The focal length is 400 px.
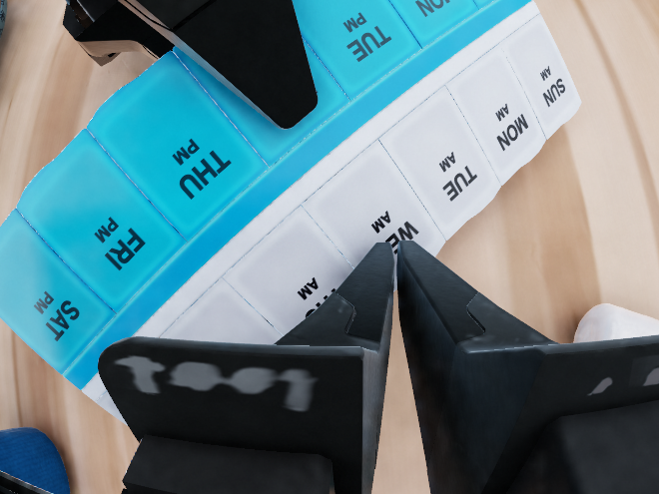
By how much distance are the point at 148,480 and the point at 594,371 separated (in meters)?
0.048

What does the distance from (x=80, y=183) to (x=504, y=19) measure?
12.8 cm

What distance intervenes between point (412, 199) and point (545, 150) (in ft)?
0.256

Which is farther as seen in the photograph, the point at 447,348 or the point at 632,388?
the point at 447,348

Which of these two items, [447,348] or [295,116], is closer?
[447,348]

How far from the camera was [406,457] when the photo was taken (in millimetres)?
122

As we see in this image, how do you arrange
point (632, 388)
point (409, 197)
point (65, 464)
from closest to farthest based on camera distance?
1. point (632, 388)
2. point (409, 197)
3. point (65, 464)

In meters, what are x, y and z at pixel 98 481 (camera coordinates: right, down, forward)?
(-0.099, 0.097, 0.128)

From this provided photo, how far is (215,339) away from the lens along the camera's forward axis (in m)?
0.098

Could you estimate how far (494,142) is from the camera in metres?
0.111

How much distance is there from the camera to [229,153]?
89 millimetres

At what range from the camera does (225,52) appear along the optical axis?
2.89 inches

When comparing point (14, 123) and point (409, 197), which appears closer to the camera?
point (409, 197)

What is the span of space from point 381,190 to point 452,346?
0.182ft

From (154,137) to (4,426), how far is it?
0.566ft

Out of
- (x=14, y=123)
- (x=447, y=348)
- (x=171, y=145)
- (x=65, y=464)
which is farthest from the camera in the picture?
(x=14, y=123)

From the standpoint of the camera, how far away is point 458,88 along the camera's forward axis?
0.103 m

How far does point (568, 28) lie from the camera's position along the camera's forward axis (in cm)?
15.4

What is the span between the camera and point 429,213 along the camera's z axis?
11.0 cm

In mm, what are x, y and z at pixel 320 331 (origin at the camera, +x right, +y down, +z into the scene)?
(-1, 13, 59)

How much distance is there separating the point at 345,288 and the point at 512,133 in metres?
0.079

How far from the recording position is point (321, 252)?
0.335 feet

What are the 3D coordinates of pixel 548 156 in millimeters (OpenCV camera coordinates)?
(88, -37, 141)
